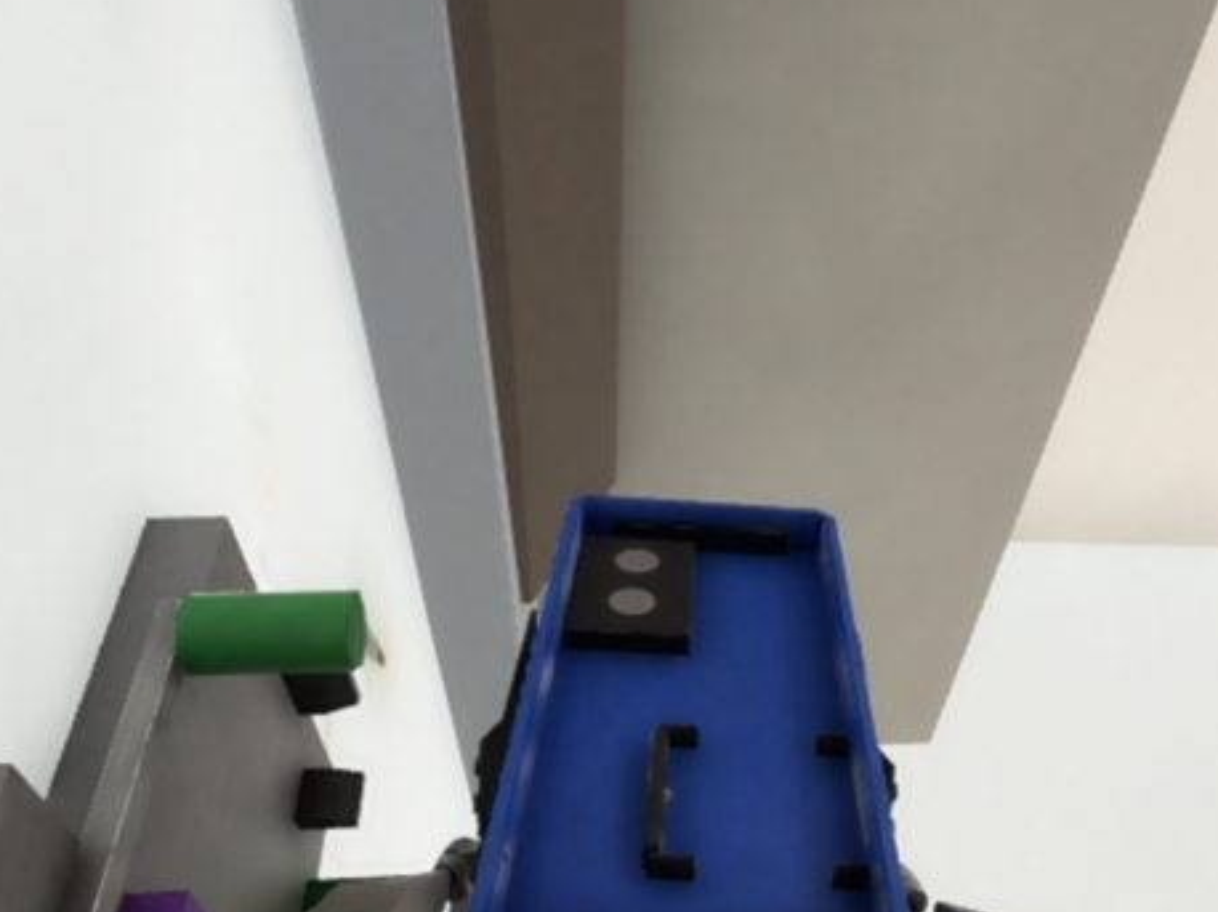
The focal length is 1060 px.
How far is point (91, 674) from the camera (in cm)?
23.9
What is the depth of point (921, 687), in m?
1.061
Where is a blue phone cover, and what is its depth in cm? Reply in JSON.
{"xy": [703, 658], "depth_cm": 29.2}
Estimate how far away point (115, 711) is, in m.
0.233
